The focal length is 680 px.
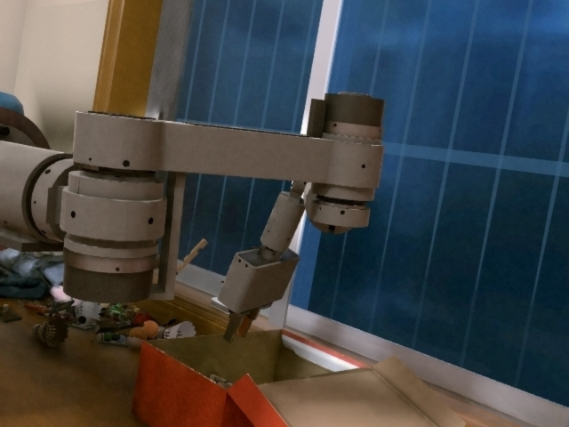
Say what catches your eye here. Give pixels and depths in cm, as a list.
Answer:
- dark brown shuttlecock (38,331): 132.6 cm
- dark rectangular slab (9,317): 144.6 cm

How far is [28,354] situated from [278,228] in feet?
1.842

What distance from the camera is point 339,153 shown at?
0.696 m

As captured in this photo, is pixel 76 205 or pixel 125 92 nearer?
pixel 76 205

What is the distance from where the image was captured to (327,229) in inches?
32.14

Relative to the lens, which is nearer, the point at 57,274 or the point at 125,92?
the point at 57,274

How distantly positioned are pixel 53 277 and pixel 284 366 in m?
0.721

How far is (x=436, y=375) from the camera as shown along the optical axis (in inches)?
45.01

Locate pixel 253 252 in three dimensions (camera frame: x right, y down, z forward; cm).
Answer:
(-4.9, 6.1, 107.3)

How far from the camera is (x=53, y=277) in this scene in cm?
168.9

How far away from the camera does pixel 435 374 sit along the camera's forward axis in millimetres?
1145

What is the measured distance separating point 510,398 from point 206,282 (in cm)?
82.8

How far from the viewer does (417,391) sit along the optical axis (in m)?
1.071

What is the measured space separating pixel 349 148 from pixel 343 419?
1.435 feet

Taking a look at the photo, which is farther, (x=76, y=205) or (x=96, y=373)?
(x=96, y=373)

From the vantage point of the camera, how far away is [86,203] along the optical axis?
0.600 m

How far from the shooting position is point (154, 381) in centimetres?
102.3

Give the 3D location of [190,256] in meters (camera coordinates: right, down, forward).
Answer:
(-0.165, 0.076, 1.188)
